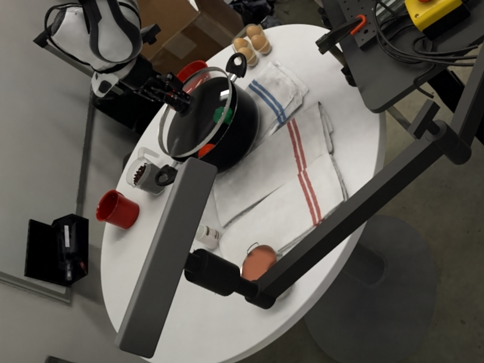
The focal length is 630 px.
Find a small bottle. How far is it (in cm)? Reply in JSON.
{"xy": [212, 235], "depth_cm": 143.1}
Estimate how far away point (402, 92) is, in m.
1.05
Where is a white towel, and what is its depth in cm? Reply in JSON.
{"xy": [306, 143], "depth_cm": 141.4}
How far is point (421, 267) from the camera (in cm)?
188.4
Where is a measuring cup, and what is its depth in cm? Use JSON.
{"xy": [146, 185], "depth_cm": 165.6}
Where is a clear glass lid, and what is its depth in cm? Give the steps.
Pixel: (208, 83)
Edges: (169, 155), (221, 68)
Apparent size = √((221 − 169)² + (155 − 68)²) = 101 px
Real size ≈ 24.2 cm
Distance = focal length × real size / apparent size = 630 × 24.2 / 101 = 151.0 cm
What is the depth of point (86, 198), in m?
2.34
